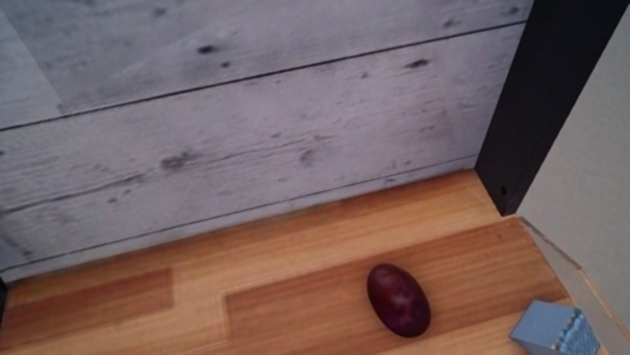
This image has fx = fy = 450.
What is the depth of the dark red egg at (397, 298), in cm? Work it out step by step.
True size: about 4.7 cm
Opposite edges: (375, 265), (421, 334)
Apparent size = sqrt((421 - 375)^2 + (334 - 265)^2) = 83 px
Distance from the camera = focal length * true size / apparent size = 450 * 4.7 / 83 = 25.5 cm
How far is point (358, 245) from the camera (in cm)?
29.9
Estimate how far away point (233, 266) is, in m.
0.294
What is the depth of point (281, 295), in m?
0.280
